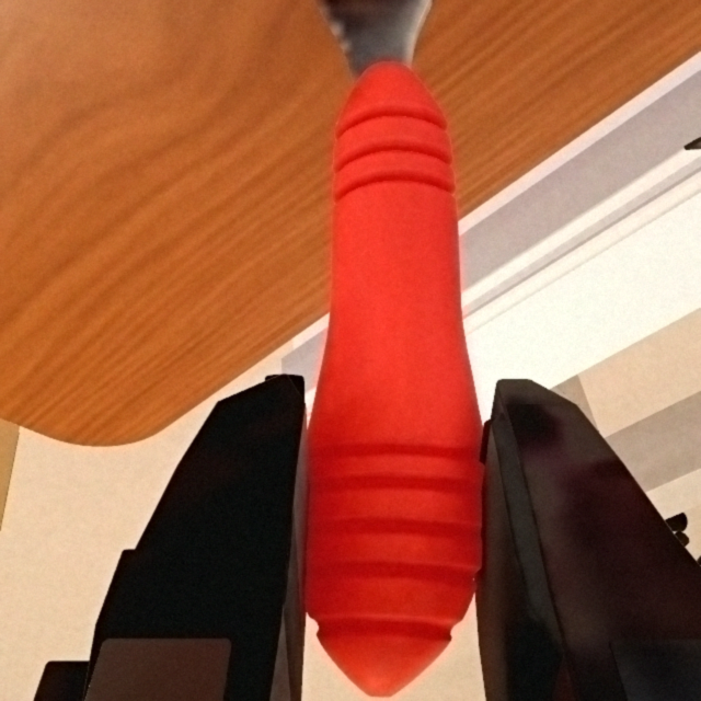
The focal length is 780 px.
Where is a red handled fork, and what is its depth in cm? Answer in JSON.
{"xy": [423, 425], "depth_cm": 9.4}
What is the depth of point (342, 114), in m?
0.112
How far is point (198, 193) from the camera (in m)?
0.223
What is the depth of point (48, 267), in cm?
23.9
